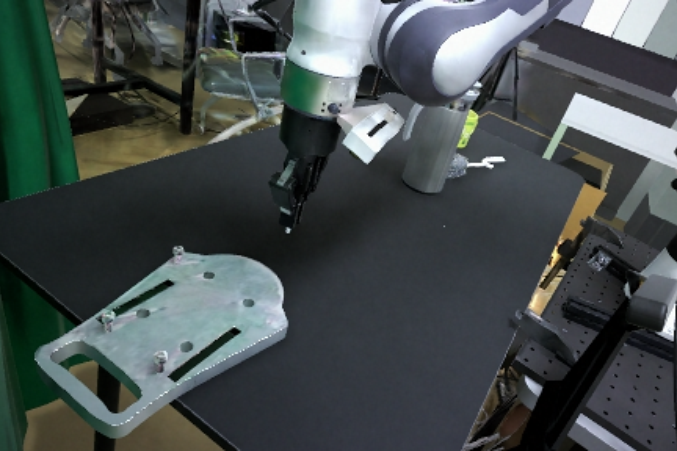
Question: Length of the metal mounting plate at x=159, y=310 (longest side)? Use centimeters.
Answer: 27.8

Question: please estimate depth for the scrubber brush at x=456, y=162
Use centimeters.
Answer: 111.9

